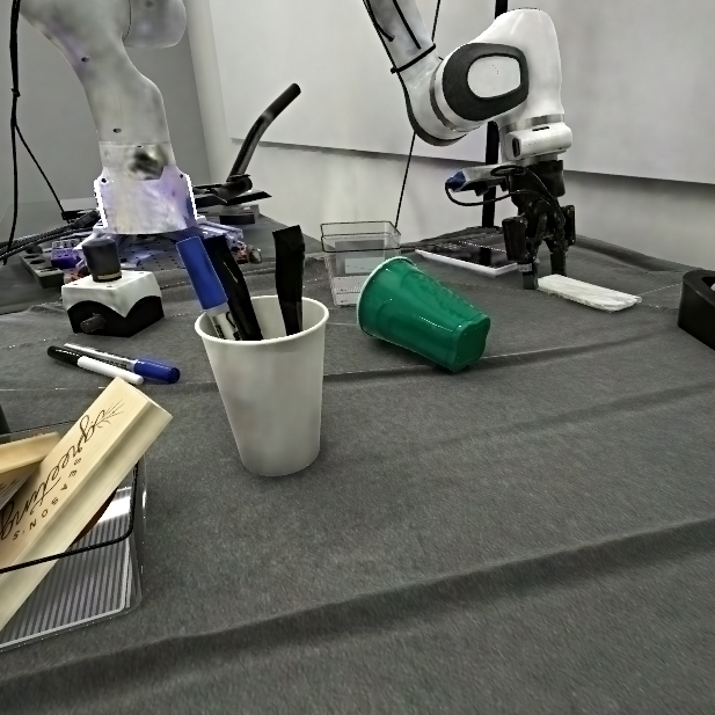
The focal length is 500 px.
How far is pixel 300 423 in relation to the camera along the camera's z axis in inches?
13.90

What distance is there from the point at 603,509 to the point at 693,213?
0.66m

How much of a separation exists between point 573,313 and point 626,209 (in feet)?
1.19

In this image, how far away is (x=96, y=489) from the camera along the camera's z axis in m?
0.27

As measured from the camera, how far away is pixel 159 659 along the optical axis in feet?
0.80

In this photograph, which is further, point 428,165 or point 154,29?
point 428,165

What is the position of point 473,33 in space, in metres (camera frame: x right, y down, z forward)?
(0.246, -0.685, 1.053)

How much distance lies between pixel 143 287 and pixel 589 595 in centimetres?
57.3

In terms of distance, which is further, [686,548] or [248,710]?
[686,548]

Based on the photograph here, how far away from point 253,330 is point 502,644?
257 millimetres

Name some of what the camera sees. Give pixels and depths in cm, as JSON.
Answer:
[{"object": "green cup", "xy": [385, 311], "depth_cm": 51.8}, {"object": "white packet", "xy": [610, 299], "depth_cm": 63.5}, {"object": "emergency stop box", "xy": [114, 303], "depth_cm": 59.5}]

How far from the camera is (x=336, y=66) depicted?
5.210 ft

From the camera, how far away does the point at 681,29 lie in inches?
27.55

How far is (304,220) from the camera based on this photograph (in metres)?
2.18

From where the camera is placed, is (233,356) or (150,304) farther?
(150,304)

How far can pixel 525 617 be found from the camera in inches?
10.02

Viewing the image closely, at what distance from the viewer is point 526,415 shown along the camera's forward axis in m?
0.43

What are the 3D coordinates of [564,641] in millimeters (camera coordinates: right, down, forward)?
(103, 141, 243)
